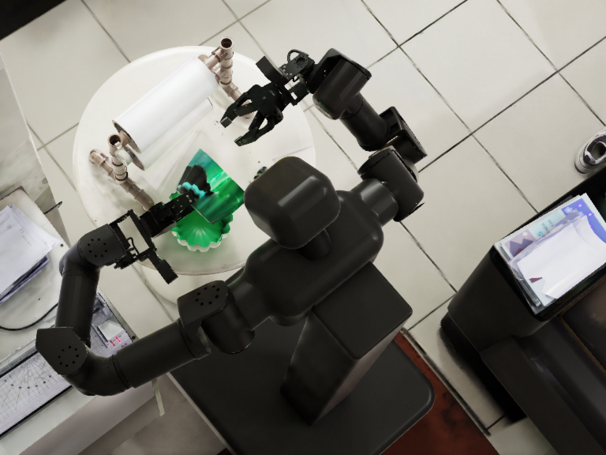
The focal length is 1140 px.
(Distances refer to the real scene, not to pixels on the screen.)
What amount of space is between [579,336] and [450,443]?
57.6cm

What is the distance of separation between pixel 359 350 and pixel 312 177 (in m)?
0.365

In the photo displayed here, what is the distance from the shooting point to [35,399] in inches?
96.96

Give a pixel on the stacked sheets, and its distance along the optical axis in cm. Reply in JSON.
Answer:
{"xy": [44, 246], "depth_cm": 258.3}

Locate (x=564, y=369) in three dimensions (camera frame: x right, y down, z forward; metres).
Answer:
(0.741, 0.401, 3.232)

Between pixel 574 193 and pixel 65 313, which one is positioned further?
pixel 574 193

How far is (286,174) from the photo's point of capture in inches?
85.78

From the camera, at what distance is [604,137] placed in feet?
12.652

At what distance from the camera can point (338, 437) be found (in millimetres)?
3311

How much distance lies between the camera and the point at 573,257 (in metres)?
3.020

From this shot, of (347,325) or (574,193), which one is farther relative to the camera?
(574,193)

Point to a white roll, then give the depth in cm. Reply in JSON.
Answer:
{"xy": [183, 93], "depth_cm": 259.1}

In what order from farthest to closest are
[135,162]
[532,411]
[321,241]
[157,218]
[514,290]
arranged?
[532,411], [514,290], [135,162], [157,218], [321,241]

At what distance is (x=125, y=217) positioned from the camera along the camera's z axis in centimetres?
248.9

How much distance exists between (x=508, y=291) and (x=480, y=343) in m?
0.510

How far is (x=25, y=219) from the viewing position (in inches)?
103.00

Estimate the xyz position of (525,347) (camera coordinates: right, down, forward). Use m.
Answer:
(0.637, 0.343, 3.269)

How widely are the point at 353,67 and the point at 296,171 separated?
1.291 feet

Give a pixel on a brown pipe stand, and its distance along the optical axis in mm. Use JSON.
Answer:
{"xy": [114, 168], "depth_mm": 2665}

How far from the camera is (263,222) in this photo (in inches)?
85.21
